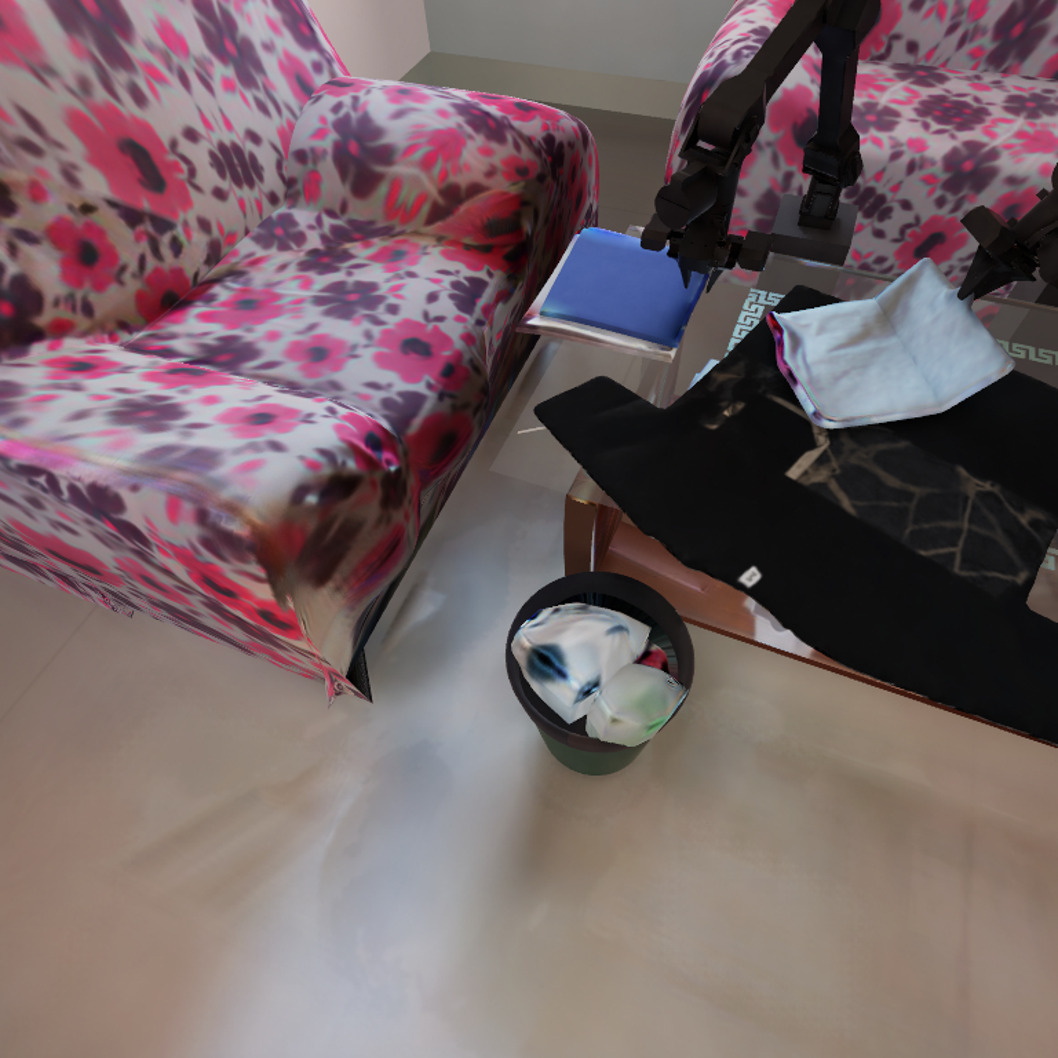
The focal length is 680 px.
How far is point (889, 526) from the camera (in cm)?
85.7
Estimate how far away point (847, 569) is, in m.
0.823
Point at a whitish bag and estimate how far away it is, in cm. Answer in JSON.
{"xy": [627, 696], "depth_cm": 90.0}
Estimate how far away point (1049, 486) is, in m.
0.883
